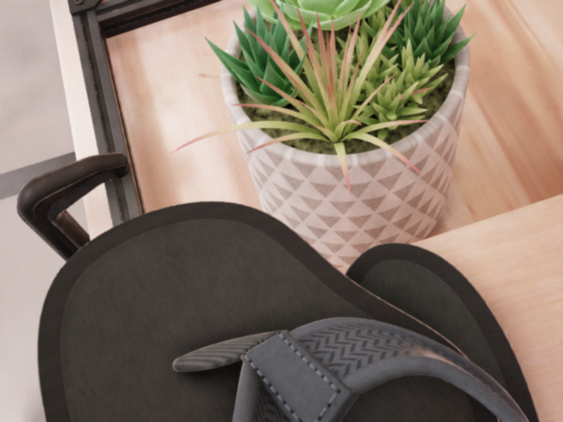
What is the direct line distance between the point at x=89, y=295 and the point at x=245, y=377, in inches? Roughly 2.4in
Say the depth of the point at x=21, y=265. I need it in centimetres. Roughly 141.4cm
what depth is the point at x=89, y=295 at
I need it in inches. Roughly 7.9in
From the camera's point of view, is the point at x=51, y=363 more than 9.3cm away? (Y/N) Y
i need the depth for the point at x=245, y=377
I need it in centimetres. Roughly 16.8cm
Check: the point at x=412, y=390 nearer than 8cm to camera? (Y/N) N
